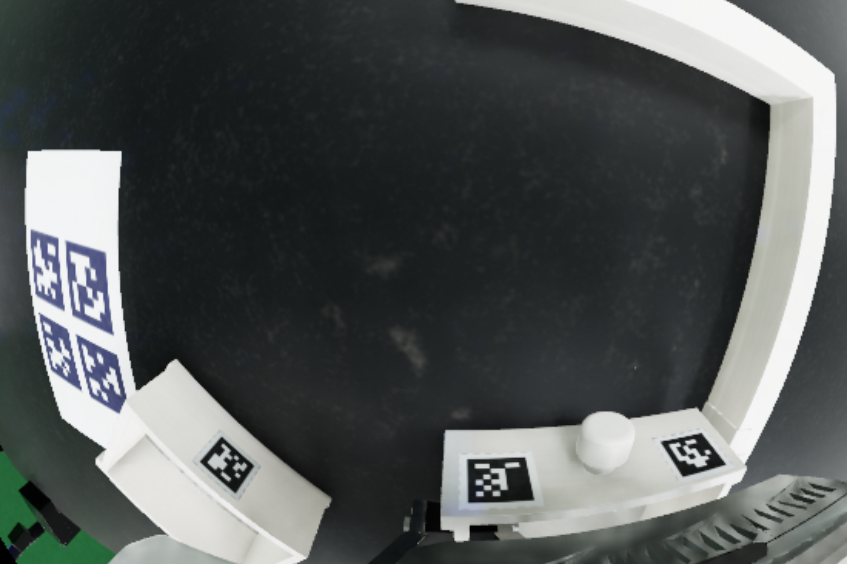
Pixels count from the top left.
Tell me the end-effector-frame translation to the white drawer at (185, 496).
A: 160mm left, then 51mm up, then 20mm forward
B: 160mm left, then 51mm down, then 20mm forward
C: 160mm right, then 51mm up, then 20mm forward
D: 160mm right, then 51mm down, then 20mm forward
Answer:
B: 160mm left, then 51mm down, then 20mm forward
